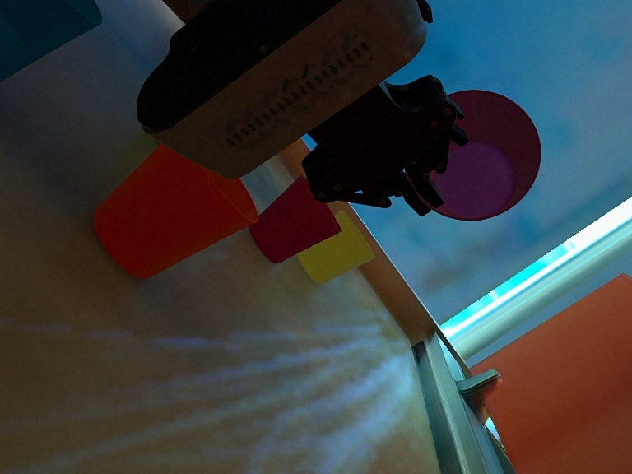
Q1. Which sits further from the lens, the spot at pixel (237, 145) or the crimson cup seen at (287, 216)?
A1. crimson cup seen at (287, 216)

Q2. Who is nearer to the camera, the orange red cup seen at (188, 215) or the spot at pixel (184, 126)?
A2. spot at pixel (184, 126)

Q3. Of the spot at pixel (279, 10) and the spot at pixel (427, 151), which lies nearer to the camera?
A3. spot at pixel (279, 10)

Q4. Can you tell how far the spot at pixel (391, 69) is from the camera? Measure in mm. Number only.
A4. 239

